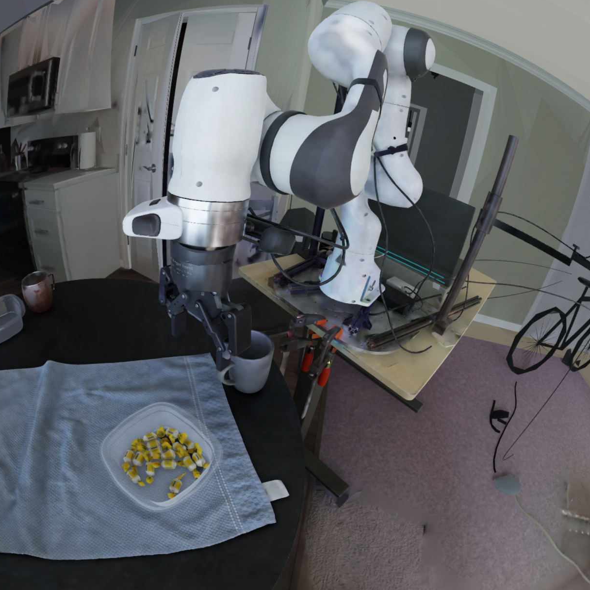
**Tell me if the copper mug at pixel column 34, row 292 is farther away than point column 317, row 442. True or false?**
false

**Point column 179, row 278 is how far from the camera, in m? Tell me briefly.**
Approximately 0.305 meters.

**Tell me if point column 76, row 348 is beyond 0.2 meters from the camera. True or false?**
true

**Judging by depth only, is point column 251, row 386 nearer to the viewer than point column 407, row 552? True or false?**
true

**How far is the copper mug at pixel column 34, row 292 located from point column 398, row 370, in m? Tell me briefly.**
~0.981 meters

